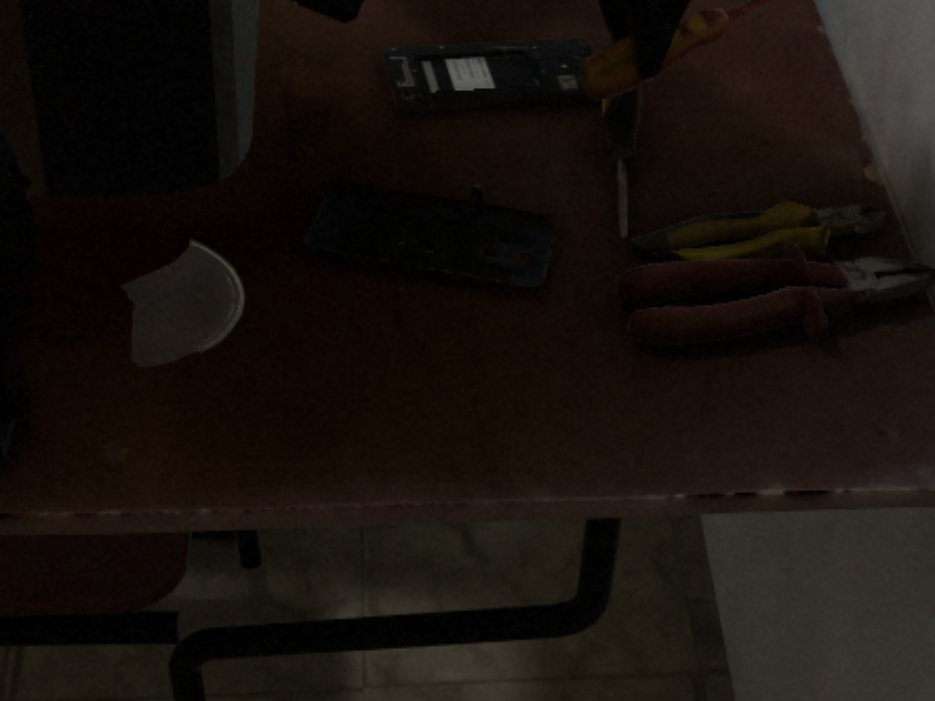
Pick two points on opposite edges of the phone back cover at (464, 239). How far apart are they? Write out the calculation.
Actual size: about 14.1 cm
Endpoints: (314, 215), (549, 254)
Size in pixels = sqrt((549 - 314)^2 + (254 - 215)^2) = 238 px
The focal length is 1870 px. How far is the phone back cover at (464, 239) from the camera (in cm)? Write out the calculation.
Distance = focal length * actual size / size in pixels = 1870 * 14.1 / 238 = 110.8 cm
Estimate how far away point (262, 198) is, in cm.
111.7
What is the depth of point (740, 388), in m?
1.038
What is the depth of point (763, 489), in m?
0.982
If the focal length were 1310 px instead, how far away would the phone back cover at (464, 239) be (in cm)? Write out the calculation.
Distance = focal length * actual size / size in pixels = 1310 * 14.1 / 238 = 77.6 cm
